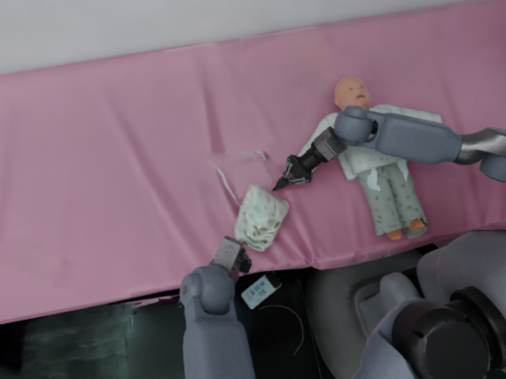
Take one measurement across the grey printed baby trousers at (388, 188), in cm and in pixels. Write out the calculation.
Physical span ≈ 18.5 cm
Edges: (381, 165), (401, 229)
Apparent span = √((401 − 381)² + (229 − 165)²) = 67 px
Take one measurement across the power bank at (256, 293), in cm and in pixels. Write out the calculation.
Physical span ≈ 14.4 cm
Edges: (245, 302), (277, 277)
Apparent span = √((277 − 245)² + (302 − 277)²) = 41 px
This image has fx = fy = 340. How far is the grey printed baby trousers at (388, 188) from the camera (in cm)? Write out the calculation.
Depth = focal length × physical span / apparent span = 340 × 18.5 / 67 = 93.9 cm
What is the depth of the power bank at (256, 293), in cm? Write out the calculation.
Depth = focal length × physical span / apparent span = 340 × 14.4 / 41 = 119.4 cm
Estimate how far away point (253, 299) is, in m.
1.22
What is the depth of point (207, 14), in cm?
108.6
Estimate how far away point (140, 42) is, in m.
1.15
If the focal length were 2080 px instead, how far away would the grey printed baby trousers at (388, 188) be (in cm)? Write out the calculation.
Depth = focal length × physical span / apparent span = 2080 × 18.5 / 67 = 574.3 cm
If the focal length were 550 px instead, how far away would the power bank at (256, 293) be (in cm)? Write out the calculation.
Depth = focal length × physical span / apparent span = 550 × 14.4 / 41 = 193.2 cm
